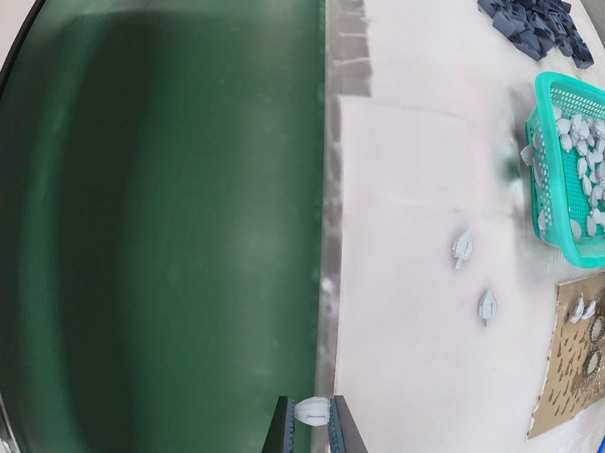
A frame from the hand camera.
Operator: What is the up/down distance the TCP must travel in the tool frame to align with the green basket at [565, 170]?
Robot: 154 mm up
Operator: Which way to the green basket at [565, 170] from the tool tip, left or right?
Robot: Right
